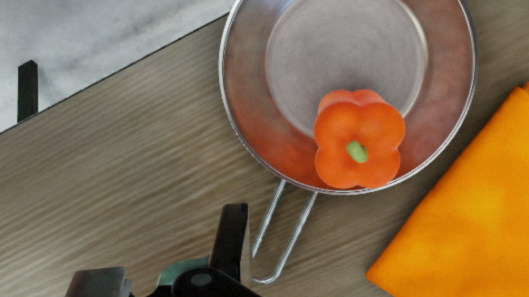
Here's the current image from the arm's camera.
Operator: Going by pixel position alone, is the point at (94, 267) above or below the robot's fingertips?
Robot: Below
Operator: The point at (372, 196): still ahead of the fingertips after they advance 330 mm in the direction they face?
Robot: No
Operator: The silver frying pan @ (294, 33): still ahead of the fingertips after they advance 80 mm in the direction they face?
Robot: Yes
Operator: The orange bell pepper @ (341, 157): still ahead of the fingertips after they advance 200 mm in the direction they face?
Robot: No
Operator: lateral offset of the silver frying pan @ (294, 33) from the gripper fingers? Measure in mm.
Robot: Left 27 mm
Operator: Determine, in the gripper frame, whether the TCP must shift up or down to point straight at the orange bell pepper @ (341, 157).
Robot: Down
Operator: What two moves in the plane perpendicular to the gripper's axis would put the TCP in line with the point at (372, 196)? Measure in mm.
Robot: Right 20 mm and down 64 mm
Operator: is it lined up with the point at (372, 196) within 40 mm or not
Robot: No
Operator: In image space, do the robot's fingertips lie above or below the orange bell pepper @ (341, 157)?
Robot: Below
